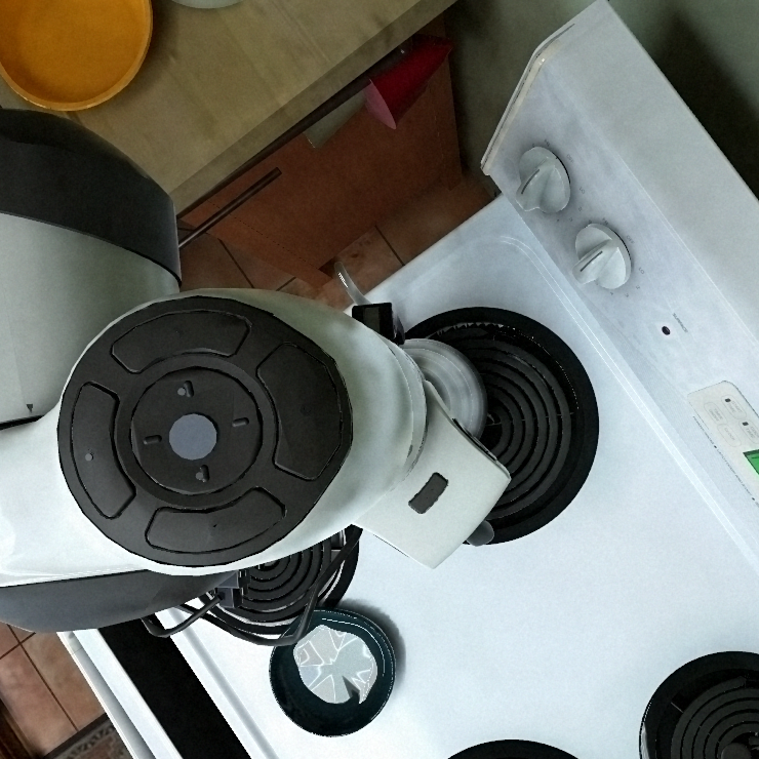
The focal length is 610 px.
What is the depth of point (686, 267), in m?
0.394
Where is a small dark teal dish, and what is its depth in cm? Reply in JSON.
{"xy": [321, 672], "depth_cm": 64.3}
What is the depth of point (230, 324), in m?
0.154
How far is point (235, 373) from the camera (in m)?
0.152
